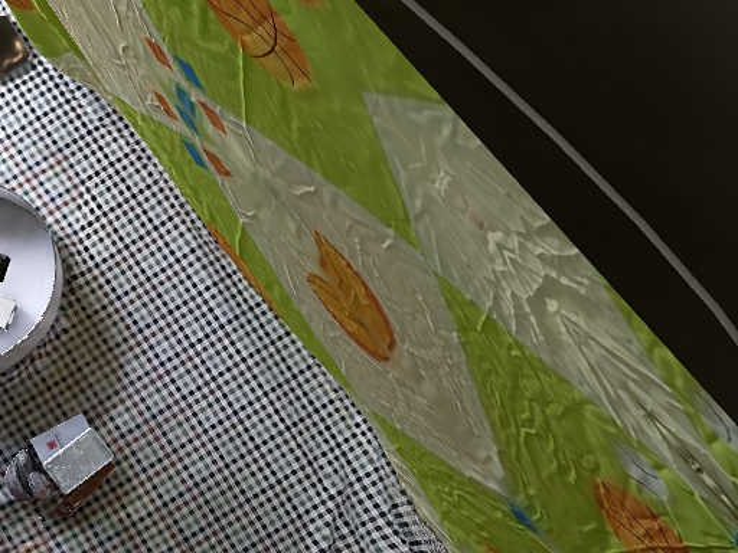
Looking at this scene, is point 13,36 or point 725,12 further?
point 13,36

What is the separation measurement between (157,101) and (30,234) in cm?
52.5

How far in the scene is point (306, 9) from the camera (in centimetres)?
130.2

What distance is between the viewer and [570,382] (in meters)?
1.40

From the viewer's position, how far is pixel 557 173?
5.353 ft

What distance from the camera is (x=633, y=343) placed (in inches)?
47.49

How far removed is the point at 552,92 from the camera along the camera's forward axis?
1.51 meters

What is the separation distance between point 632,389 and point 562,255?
139 millimetres

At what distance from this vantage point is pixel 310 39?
4.413ft

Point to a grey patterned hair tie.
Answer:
(20, 483)

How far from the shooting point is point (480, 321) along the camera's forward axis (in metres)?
1.49

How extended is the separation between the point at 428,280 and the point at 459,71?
23.6cm

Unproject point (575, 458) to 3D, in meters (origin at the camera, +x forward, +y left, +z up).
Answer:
(1.537, -0.185, -0.163)

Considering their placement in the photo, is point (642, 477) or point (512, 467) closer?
point (642, 477)

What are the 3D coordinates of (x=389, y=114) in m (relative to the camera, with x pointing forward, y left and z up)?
(1.308, -0.016, 0.123)

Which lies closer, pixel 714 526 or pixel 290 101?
pixel 714 526

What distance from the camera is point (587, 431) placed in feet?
4.76

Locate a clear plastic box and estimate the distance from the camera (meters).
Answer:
(68, 477), 2.361 meters

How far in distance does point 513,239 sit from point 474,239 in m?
0.08
